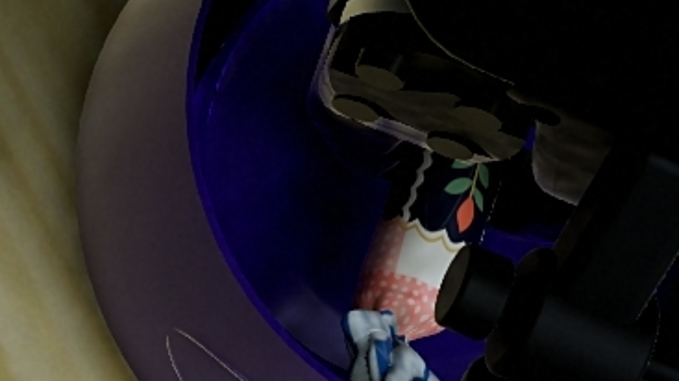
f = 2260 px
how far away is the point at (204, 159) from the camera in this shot 30.5 cm
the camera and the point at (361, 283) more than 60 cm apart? No
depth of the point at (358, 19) 20.7 cm
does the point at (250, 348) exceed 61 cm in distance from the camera No
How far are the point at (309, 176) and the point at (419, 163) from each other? 2.5 cm
